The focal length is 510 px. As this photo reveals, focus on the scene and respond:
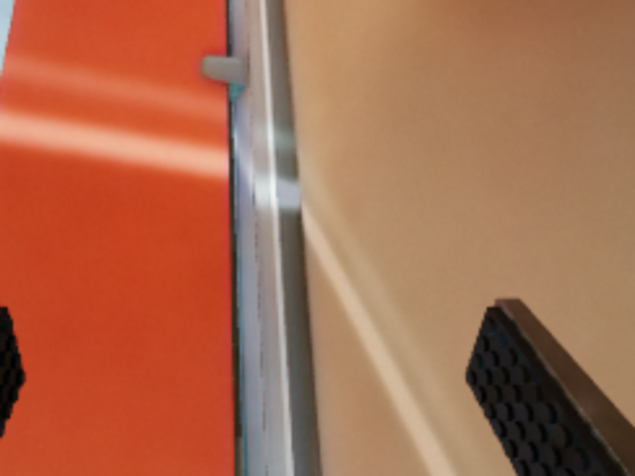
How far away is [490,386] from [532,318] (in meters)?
0.015

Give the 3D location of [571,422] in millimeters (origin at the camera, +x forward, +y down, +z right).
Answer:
(89, 27, 36)

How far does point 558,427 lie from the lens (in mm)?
90

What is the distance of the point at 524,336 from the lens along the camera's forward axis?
103mm

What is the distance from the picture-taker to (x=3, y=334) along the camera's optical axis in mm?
88

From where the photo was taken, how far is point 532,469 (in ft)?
0.326

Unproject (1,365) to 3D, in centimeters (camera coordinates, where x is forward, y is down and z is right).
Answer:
(8.8, 2.4, -5.9)

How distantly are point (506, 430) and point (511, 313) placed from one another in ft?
0.069

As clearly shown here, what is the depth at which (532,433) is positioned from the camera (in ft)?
0.318

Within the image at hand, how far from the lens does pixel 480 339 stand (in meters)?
0.112

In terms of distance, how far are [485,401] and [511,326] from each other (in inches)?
0.70

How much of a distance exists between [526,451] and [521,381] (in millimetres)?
11

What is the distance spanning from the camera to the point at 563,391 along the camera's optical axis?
9.4cm

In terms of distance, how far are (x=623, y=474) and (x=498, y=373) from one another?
26 mm

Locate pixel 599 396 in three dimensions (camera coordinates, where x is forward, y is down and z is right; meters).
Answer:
(0.093, 0.024, 0.042)

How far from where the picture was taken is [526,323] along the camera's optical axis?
105 millimetres

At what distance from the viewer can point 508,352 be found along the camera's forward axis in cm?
10.2

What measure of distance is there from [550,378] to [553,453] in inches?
0.44
